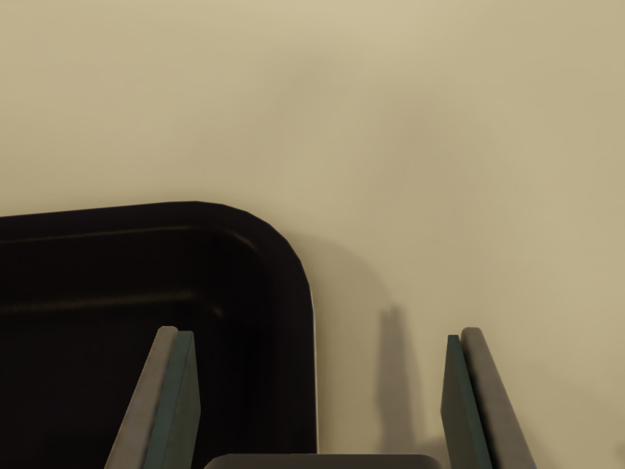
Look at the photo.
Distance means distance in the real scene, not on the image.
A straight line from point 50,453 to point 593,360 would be 14.5 cm long.
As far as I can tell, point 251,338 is 21.3 cm from the camera.
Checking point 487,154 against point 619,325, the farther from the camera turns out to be point 487,154.
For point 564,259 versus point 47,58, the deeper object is point 47,58.
